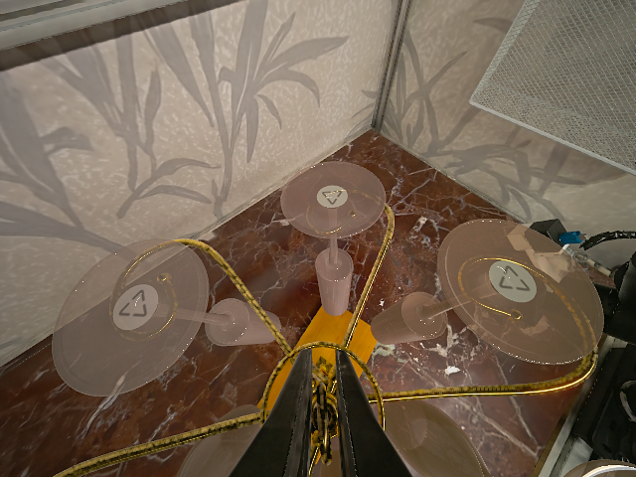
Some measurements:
farther from camera: the clear wine glass at column 503, row 307 or the white mesh basket at column 491, row 65?

Probably the white mesh basket.

farther from camera: the spot at column 168, row 425 or the spot at column 559, row 234?

Probably the spot at column 168, row 425.

farther from camera: the spot at column 334, row 155 or the spot at column 618, row 458?

Probably the spot at column 334, row 155.

farther from camera: the spot at column 447, row 357 or the spot at column 406, row 195?

Probably the spot at column 406, row 195.

Depth of the wine glass rack at column 329, row 335 from the viewer?

It's roughly 38.4 centimeters from the lens.

What's the distance to the spot at column 138, row 406 from the camera position?

Looks like 36.1 centimeters.

How far are the clear wine glass at column 503, row 307 and the spot at column 138, row 406 from each other?

About 54.1 centimeters, straight-line.

